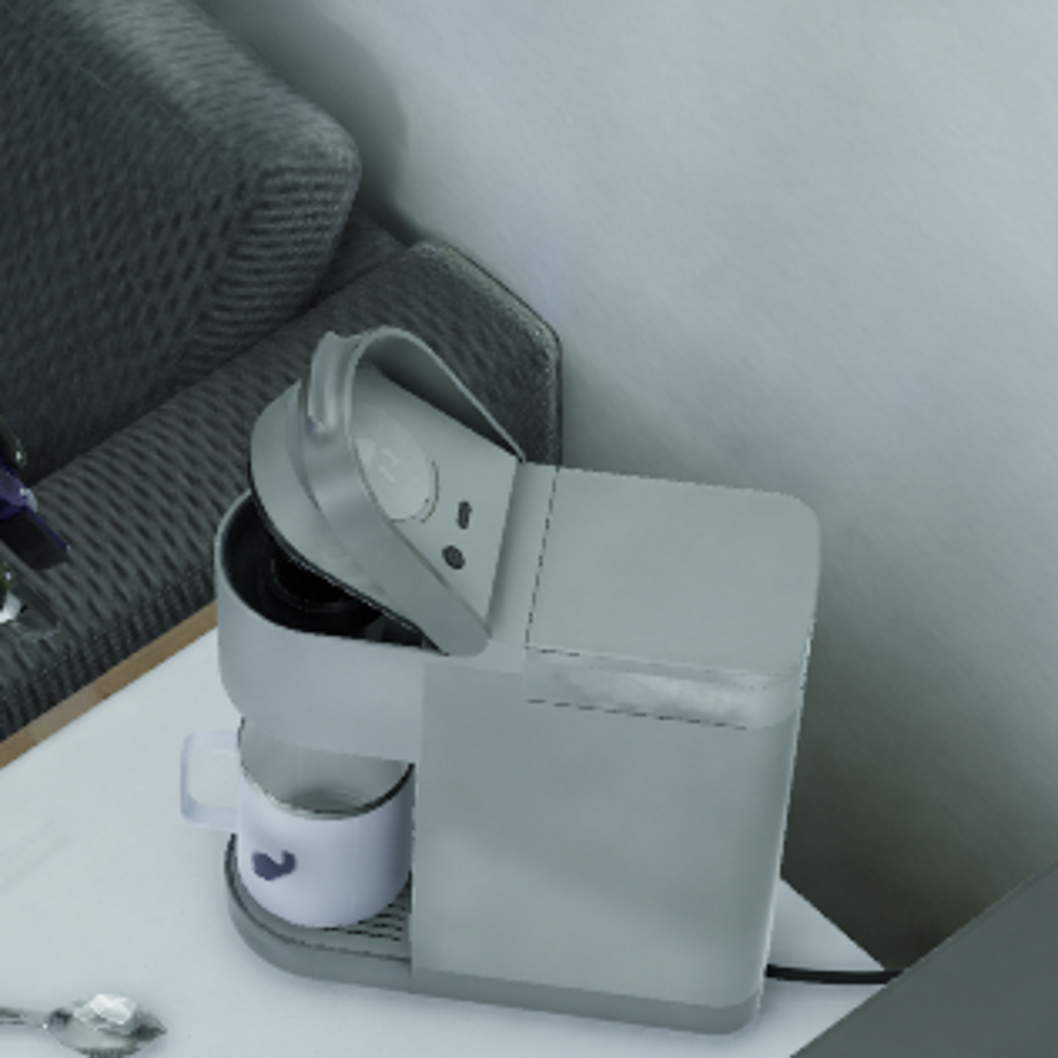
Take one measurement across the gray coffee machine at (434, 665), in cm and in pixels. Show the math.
Real span ~ 26.8 cm
Edges: (217, 636), (799, 715)
Span in the image = sqrt((799 - 217)**2 + (715 - 636)**2) = 587 px
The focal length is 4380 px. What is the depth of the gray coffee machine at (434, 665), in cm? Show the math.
Depth = focal length * real span / span in the image = 4380 * 26.8 / 587 = 200.0 cm
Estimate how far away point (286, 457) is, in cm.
194.1
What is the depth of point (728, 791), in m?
2.013
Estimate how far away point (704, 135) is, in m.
2.325
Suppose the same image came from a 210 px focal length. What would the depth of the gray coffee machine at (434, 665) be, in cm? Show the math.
Depth = focal length * real span / span in the image = 210 * 26.8 / 587 = 9.6 cm
